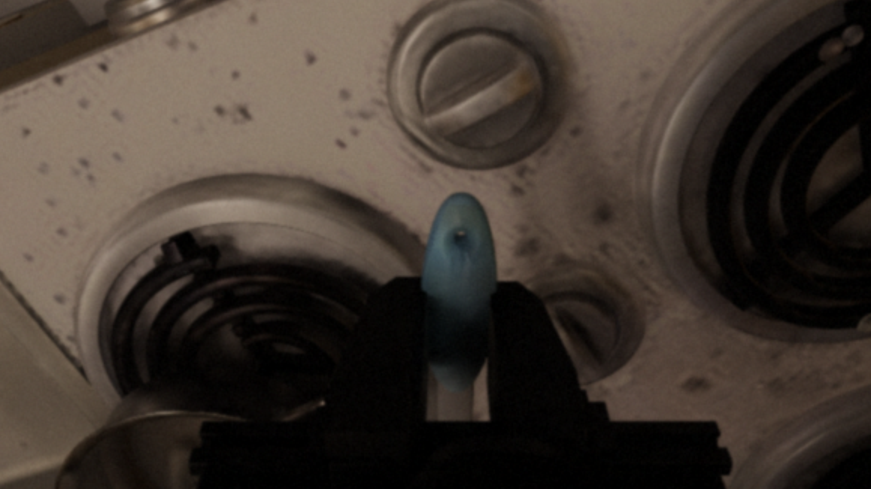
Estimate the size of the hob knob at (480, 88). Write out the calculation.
Actual span ≈ 3.4 cm
Opposite edges: (418, 88), (540, 88)
Apparent span = 540 - 418 = 122 px
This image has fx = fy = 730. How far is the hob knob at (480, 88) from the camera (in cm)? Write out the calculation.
Depth = focal length · actual span / apparent span = 730 · 3.4 / 122 = 20.3 cm
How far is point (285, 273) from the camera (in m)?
0.23
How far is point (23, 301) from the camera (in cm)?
25.7
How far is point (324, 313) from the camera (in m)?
0.23
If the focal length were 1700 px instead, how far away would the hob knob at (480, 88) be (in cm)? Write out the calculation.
Depth = focal length · actual span / apparent span = 1700 · 3.4 / 122 = 47.4 cm
